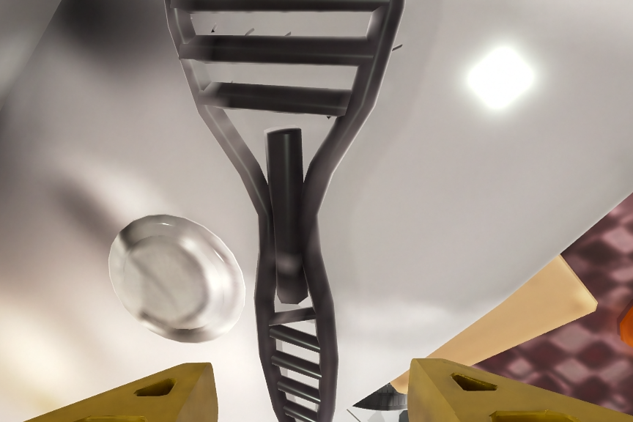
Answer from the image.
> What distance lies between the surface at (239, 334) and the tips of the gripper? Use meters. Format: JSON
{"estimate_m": 0.090}
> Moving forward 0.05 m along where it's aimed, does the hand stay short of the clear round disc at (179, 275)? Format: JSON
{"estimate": true}
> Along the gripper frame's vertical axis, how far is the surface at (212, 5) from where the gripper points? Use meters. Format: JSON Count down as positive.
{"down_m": -0.062}
